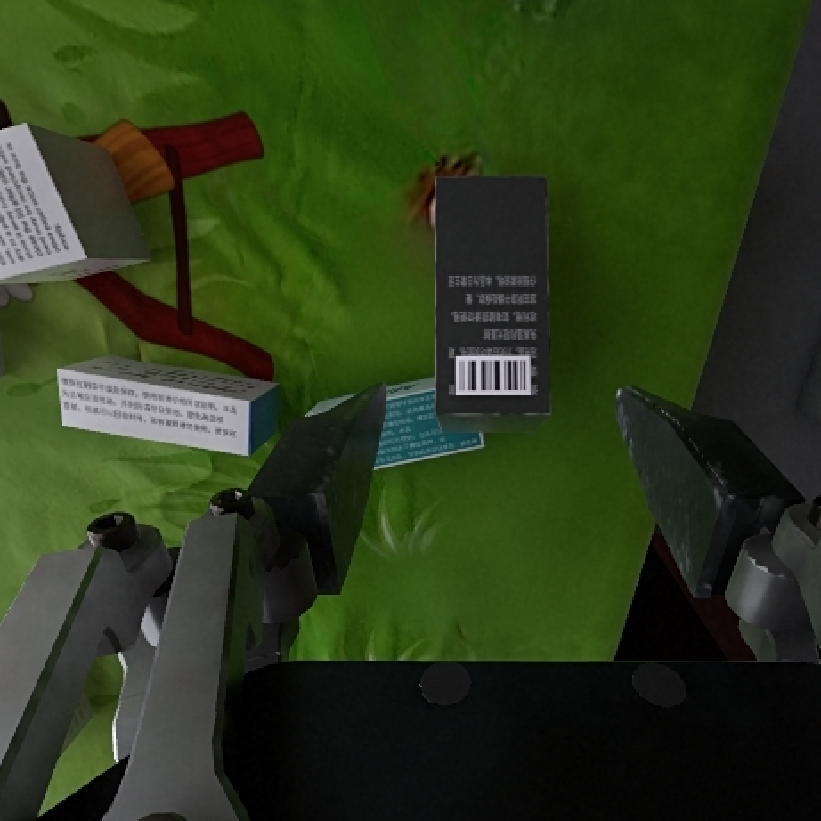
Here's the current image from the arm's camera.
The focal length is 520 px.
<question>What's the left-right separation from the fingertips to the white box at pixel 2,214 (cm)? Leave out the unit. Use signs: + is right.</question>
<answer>-16.1</answer>
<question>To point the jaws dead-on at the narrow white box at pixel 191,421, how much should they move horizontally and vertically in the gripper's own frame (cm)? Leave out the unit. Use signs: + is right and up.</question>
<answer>(-11.7, -3.6)</answer>
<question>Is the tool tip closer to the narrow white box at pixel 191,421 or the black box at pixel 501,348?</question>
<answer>black box</answer>
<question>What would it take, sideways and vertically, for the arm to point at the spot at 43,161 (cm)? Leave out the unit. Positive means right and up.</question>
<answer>(-14.3, +5.1)</answer>
